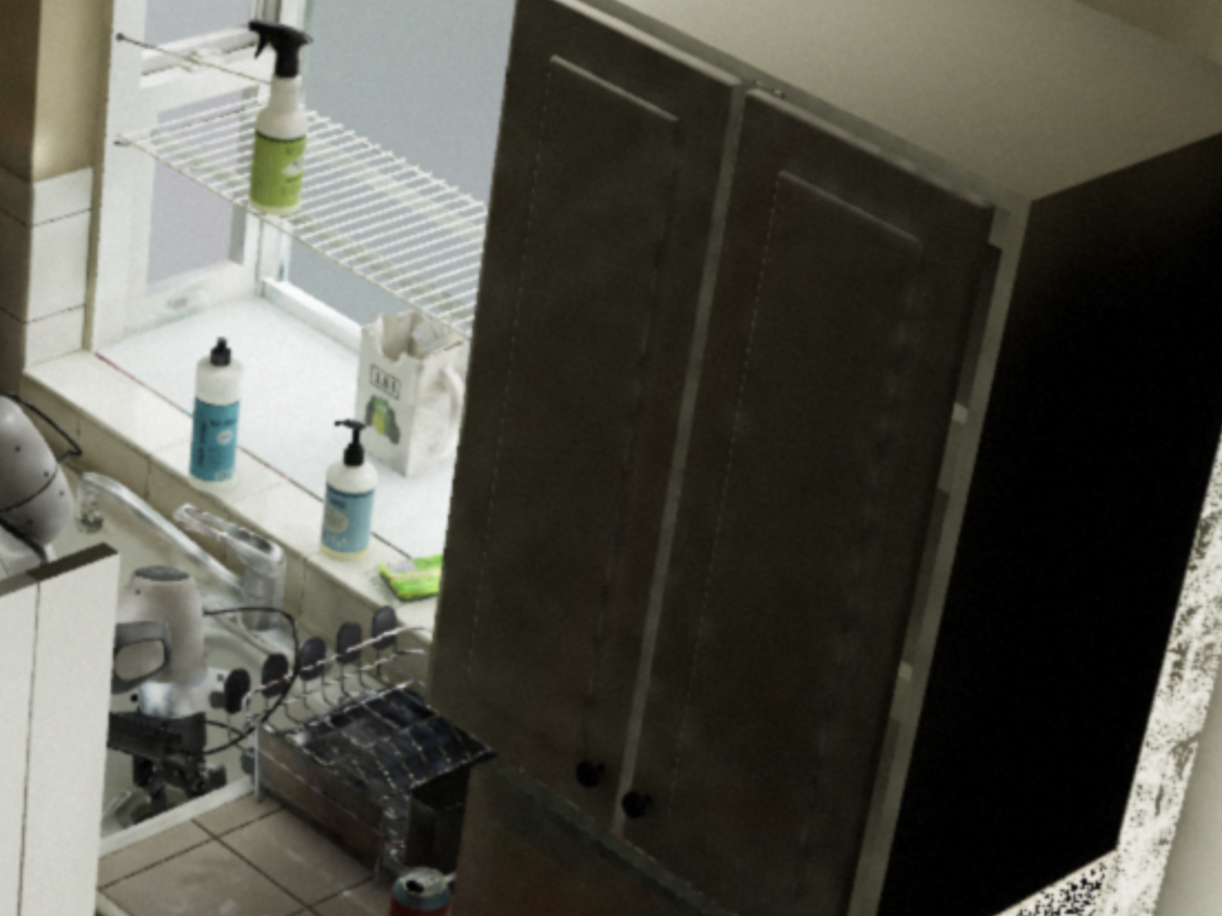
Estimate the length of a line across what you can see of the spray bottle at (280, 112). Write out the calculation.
True span ~ 25.0 cm
Edges: (280, 24), (280, 215)
Span in the image = 215 - 24 = 191 px
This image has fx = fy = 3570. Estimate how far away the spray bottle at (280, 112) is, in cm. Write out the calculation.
Distance from the camera = focal length * true span / span in the image = 3570 * 25.0 / 191 = 467.3 cm
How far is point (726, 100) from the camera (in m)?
3.16
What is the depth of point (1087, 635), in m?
3.40
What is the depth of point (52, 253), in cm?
482.3
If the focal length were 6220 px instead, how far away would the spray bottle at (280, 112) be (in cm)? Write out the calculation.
Distance from the camera = focal length * true span / span in the image = 6220 * 25.0 / 191 = 814.1 cm
